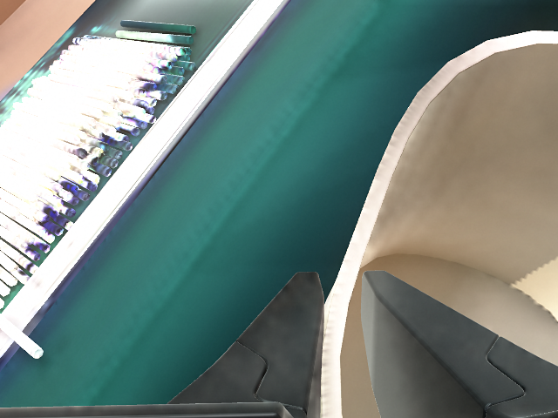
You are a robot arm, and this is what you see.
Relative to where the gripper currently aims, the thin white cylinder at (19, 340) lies 18.6 cm left and 17.1 cm down.
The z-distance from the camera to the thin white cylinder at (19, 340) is 40.3 cm.
